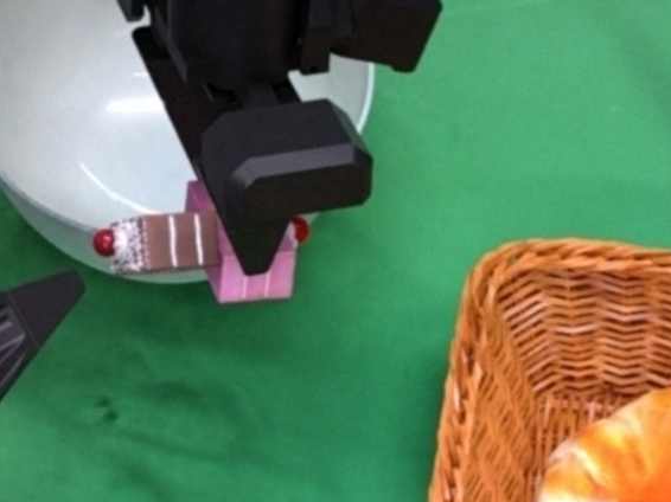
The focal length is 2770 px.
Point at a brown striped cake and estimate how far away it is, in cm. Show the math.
Position in the image: (152, 256)
Opposite edges: (153, 214), (157, 273)
Span in pixels = sqrt((157 - 153)^2 + (273 - 214)^2) = 59 px
Real span: about 2.5 cm
Depth = focal length * real span / span in pixels = 2770 * 2.5 / 59 = 117.4 cm
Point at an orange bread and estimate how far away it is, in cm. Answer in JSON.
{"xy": [639, 468], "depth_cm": 128.2}
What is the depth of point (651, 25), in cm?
147.6
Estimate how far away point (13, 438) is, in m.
1.34
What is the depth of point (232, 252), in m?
1.19
